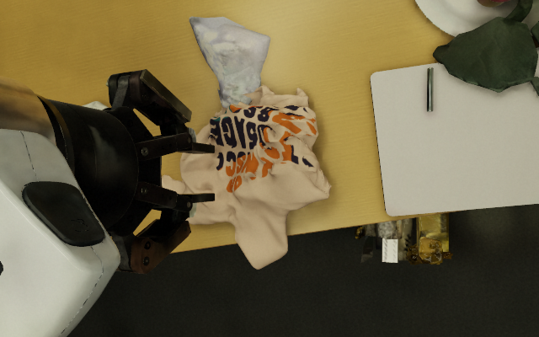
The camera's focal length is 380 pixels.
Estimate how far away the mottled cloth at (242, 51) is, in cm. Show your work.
Actual size ~ 9.9 cm
Edges: (208, 65), (270, 41)
Size in the image = sqrt((270 - 208)**2 + (65 - 41)**2) = 66 px
Depth = focal length * actual size / size in the image = 380 * 9.9 / 66 = 57.0 cm
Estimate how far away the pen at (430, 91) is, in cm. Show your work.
Actual size ~ 5.9 cm
Edges: (430, 67), (430, 112)
Size in the image = 112 - 67 = 45 px
Depth = focal length * actual size / size in the image = 380 * 5.9 / 45 = 49.8 cm
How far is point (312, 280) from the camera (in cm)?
127.4
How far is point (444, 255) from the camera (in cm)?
88.5
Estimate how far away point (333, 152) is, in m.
0.54
